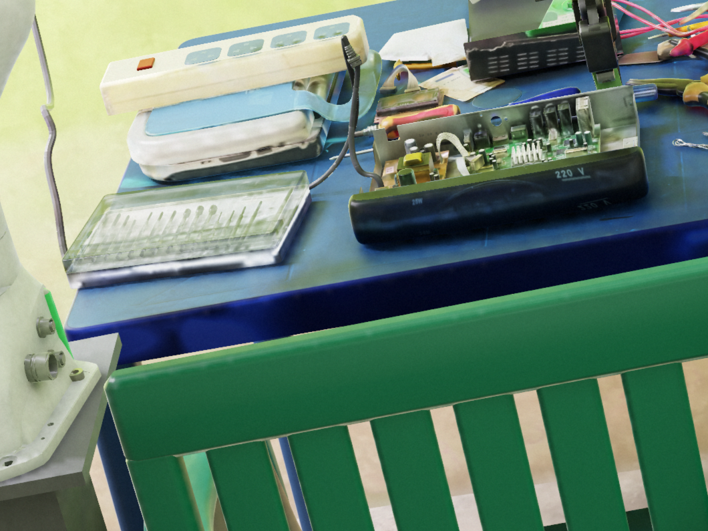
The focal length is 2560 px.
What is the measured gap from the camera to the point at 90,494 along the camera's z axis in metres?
2.13

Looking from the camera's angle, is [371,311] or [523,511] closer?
[523,511]

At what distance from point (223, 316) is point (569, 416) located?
534 mm

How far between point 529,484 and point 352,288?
1.496 feet

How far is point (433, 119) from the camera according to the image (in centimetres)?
236.1

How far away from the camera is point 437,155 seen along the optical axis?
236.5 centimetres

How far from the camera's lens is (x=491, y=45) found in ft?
8.26

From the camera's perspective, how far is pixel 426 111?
2.44 m

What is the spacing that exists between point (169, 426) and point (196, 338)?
46.9 centimetres

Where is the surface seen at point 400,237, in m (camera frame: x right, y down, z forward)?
(0.040, -0.024, 2.225)

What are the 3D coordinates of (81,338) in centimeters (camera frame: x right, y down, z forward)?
(-23.6, 6.3, 222.2)

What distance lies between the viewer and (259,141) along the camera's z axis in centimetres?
244.5

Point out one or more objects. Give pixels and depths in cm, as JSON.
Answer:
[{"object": "flat white packet", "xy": [439, 43], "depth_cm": 261.4}, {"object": "black power cord", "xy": [353, 58], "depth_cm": 228.6}, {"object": "receiver box", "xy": [579, 140], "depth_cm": 230.8}, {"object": "power strip", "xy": [173, 75], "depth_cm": 252.4}, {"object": "white rounded case", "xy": [278, 133], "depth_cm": 244.0}, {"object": "clear lid case", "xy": [261, 209], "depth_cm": 229.1}]

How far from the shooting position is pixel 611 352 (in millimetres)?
1710

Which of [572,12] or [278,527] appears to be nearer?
[278,527]

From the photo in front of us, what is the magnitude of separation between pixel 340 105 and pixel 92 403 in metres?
0.56

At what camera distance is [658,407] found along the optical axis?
173.3 centimetres

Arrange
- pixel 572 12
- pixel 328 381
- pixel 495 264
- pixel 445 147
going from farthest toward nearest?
pixel 572 12 → pixel 445 147 → pixel 495 264 → pixel 328 381
